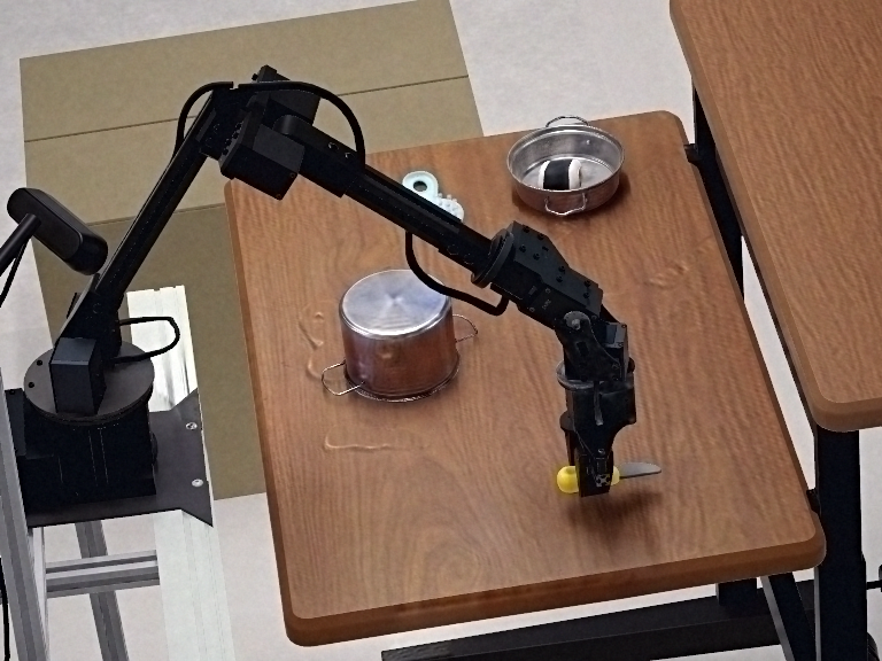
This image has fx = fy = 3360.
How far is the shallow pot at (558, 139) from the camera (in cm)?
306.0
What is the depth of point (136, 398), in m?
2.54
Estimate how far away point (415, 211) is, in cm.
241.7
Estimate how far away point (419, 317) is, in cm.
267.3
